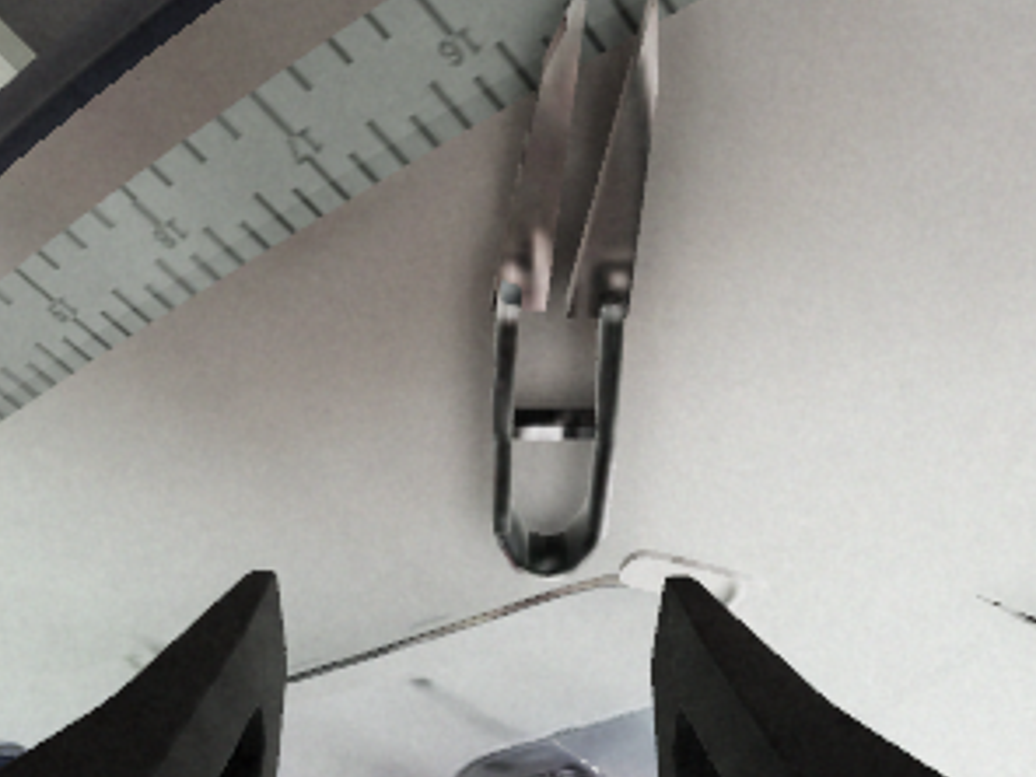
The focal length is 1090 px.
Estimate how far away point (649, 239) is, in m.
0.150
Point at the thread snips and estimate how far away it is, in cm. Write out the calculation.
Pixel: (523, 250)
Endpoints: (497, 269), (632, 284)
Size in the image = √((632 - 497)² + (284 - 269)²) = 136 px
Physical size ≈ 1.9 cm
Distance = focal length · physical size / size in the image = 1090 · 1.9 / 136 = 15.2 cm
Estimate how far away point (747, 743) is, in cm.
8.0
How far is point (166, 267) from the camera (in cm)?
15.5
